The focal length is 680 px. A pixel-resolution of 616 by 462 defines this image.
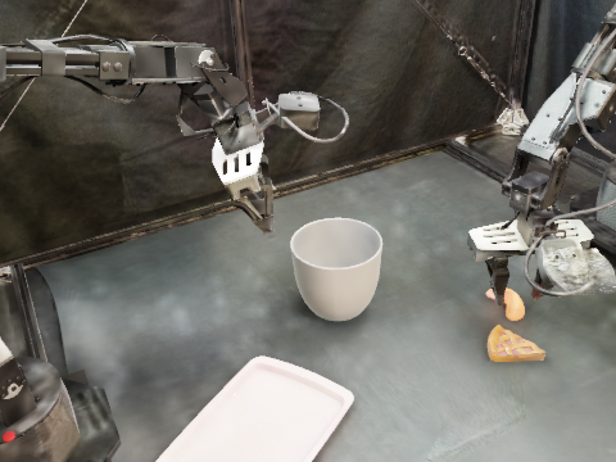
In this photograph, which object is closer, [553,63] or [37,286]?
[37,286]

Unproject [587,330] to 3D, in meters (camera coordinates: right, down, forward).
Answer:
(0.373, 0.133, 0.921)

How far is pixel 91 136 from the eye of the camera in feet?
3.497

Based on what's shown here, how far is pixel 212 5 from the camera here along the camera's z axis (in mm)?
1068

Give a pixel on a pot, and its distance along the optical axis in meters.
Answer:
[340, 256], 1.002 meters

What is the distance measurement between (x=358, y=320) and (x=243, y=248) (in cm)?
26.2

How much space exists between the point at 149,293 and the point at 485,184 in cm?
64.6

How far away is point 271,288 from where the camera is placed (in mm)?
1026

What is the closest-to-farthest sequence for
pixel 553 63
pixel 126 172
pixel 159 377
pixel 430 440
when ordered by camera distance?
pixel 430 440 → pixel 159 377 → pixel 126 172 → pixel 553 63

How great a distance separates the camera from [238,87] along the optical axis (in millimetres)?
776

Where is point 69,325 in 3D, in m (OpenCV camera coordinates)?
(-0.343, 0.136, 0.964)

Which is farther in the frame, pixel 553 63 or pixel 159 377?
pixel 553 63

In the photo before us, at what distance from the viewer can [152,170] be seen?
1.151 metres

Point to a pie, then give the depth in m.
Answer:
(507,350), 0.868 m

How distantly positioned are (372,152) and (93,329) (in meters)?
0.667

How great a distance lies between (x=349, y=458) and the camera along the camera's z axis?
756 millimetres

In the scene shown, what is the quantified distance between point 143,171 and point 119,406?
447 mm

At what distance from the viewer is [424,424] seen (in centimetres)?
79.4

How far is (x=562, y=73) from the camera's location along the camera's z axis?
1333 mm
